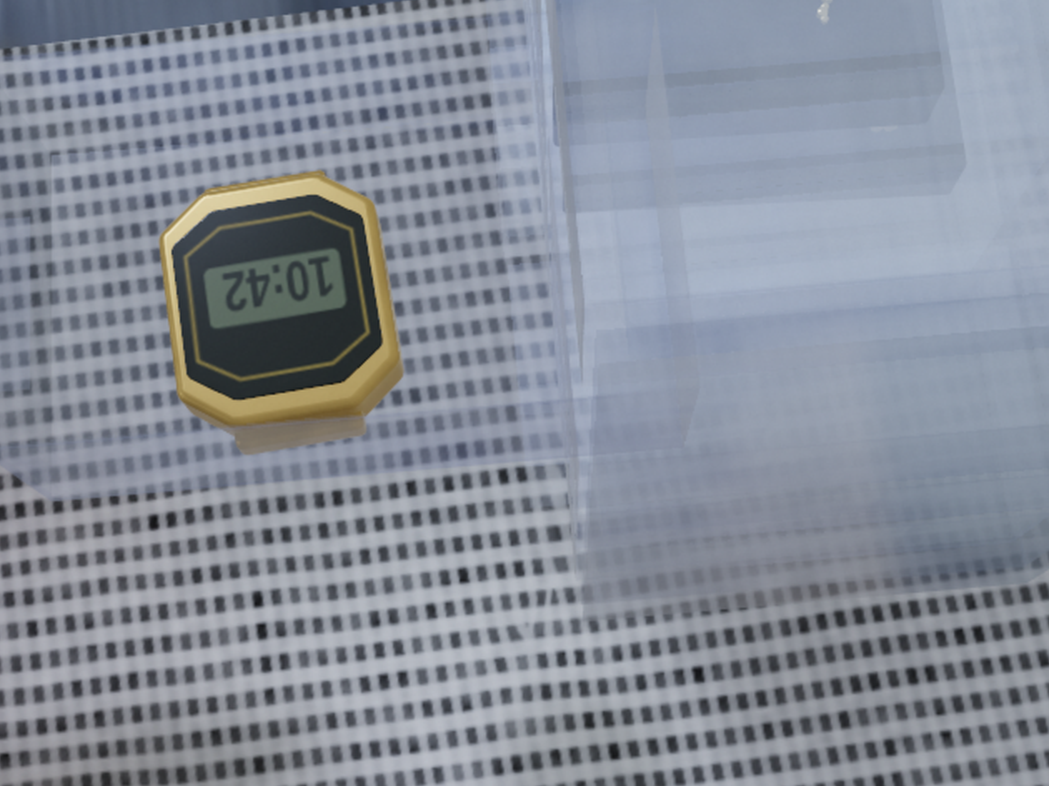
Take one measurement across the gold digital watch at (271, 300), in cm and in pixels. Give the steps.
Actual size ~ 3.1 cm
Opposite edges: (168, 313), (391, 285)
Size in pixels = sqrt((391 - 168)**2 + (313 - 285)**2) = 225 px
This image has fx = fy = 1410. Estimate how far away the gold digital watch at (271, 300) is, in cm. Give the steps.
Depth = focal length * actual size / size in pixels = 1410 * 3.1 / 225 = 19.4 cm
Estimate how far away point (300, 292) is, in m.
0.197
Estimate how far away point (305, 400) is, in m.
0.193
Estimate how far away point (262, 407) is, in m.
0.193
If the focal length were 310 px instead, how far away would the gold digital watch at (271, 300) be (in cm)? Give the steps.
Depth = focal length * actual size / size in pixels = 310 * 3.1 / 225 = 4.3 cm
